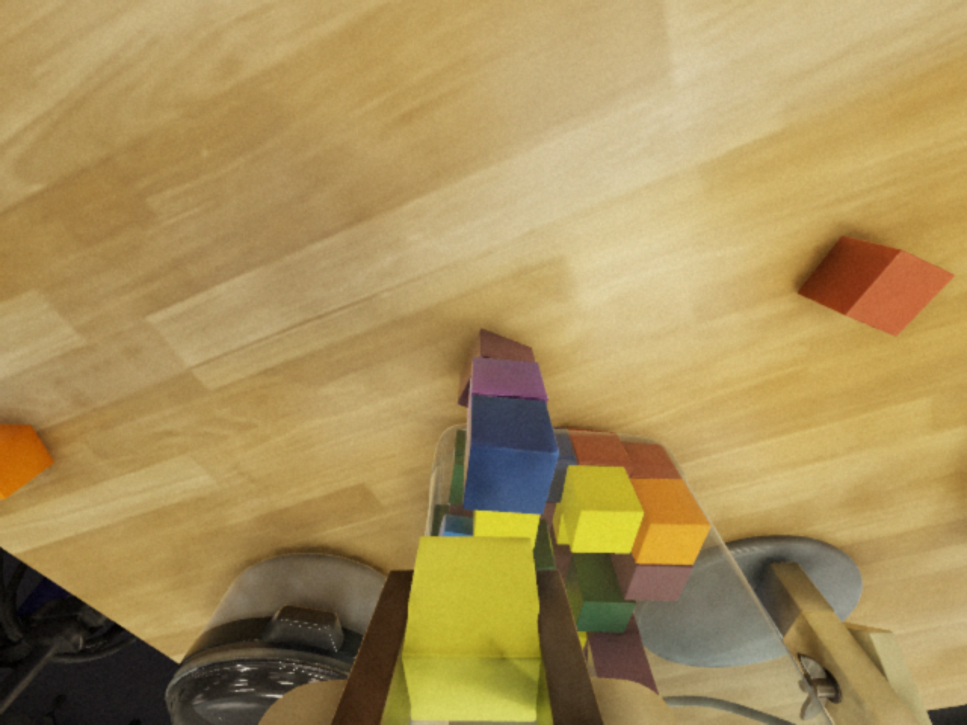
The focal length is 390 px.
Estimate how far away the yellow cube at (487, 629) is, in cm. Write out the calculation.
Real span: about 2.5 cm
Edge pixels: (406, 629), (537, 629)
Apparent span = 537 - 406 = 131 px
Distance from the camera = focal length * real span / apparent span = 390 * 2.5 / 131 = 7.4 cm
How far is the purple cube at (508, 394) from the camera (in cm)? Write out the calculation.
Real span: about 2.6 cm
Edge pixels: (470, 394), (546, 394)
Apparent span = 546 - 470 = 76 px
Distance from the camera = focal length * real span / apparent span = 390 * 2.6 / 76 = 13.3 cm
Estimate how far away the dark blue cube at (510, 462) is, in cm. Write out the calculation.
Real span: about 3.4 cm
Edge pixels: (507, 511), (516, 398)
Apparent span = sqrt((516 - 507)^2 + (511 - 398)^2) = 113 px
Distance from the camera = focal length * real span / apparent span = 390 * 3.4 / 113 = 11.7 cm
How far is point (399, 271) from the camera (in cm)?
16.0
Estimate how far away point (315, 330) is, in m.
0.17
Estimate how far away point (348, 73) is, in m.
0.13
